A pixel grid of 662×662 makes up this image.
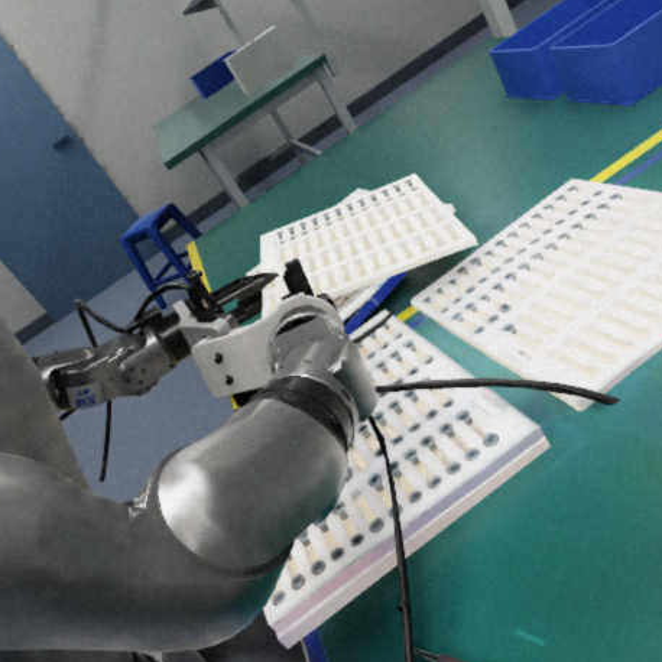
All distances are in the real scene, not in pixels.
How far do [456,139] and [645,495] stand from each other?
2.263 feet

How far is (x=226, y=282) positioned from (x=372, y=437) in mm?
542

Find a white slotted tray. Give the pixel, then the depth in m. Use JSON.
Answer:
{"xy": [638, 291], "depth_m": 0.486}

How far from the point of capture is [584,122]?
759 millimetres

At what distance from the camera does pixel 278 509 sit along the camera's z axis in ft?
0.87

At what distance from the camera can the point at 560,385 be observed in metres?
0.42

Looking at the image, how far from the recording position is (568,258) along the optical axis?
21.80 inches

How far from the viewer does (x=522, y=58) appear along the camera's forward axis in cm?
85.9

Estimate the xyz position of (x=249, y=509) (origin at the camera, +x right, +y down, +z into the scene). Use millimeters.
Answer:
(-33, 72, 254)

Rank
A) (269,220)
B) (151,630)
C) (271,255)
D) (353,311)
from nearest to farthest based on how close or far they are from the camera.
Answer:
1. (151,630)
2. (353,311)
3. (271,255)
4. (269,220)

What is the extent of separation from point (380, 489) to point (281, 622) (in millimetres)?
109

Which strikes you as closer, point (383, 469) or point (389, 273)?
point (383, 469)

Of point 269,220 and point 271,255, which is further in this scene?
point 269,220

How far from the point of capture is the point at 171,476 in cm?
25.5

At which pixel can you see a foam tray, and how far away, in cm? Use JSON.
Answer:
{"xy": [334, 603], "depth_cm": 40.1}

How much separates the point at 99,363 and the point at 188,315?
97 millimetres

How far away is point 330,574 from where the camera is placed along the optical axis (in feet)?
1.32

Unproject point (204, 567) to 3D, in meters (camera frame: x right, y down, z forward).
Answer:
(-0.048, 0.089, 0.239)

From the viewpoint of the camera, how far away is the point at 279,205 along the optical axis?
1.15 metres
